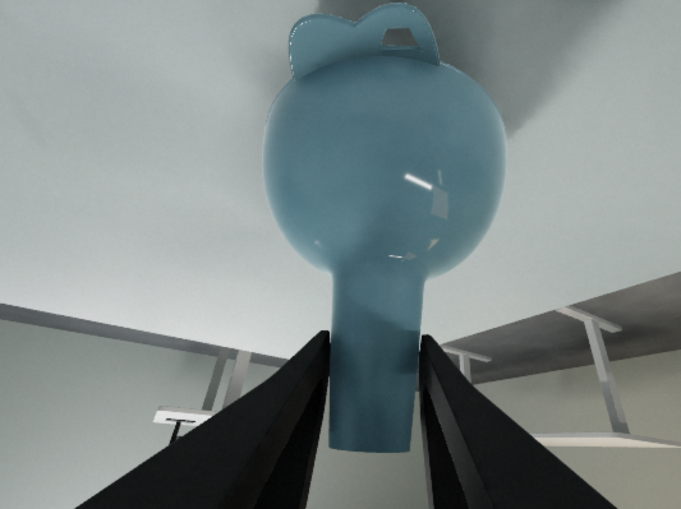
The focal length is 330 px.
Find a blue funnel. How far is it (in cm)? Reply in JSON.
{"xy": [399, 158], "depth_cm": 9.5}
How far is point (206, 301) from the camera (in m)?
0.378
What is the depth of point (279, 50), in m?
0.135
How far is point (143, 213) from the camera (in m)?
0.238
